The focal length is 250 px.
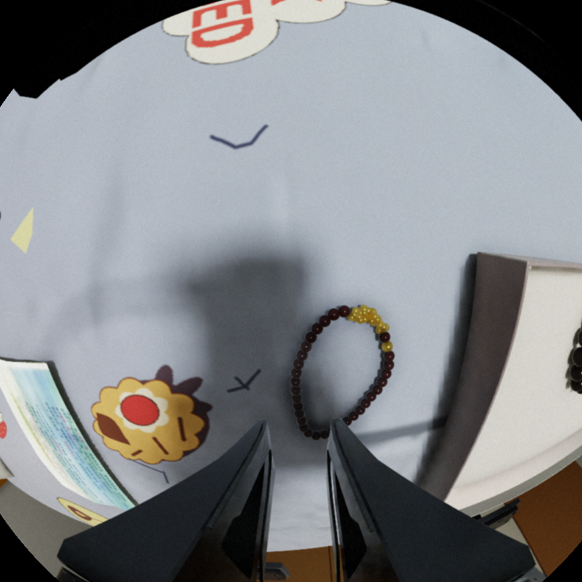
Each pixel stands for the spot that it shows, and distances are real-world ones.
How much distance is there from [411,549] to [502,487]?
22.6 centimetres

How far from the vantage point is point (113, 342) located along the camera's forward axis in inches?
4.58

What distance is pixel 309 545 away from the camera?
18.9 centimetres

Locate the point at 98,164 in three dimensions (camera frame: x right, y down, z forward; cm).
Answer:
(-10.6, -7.2, 9.8)

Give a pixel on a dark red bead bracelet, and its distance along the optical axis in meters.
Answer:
[364, 315], 0.104 meters

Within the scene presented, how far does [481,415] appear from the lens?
80 millimetres

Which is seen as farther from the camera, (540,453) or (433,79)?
(540,453)

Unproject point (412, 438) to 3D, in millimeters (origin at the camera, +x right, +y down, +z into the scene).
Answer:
(74, 89, 121)

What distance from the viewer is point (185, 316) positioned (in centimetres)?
11.4

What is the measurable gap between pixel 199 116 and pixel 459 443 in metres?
0.21

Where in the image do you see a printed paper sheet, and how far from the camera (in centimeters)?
(58, 429), 12.0 centimeters

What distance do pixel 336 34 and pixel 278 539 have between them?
0.42 m

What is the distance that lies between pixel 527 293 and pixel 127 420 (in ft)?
0.85

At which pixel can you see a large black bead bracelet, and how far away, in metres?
[578,361], 0.089 metres

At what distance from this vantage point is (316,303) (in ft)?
0.37

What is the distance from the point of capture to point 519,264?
2.70 inches

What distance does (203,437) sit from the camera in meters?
0.13

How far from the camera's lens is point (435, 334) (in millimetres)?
111
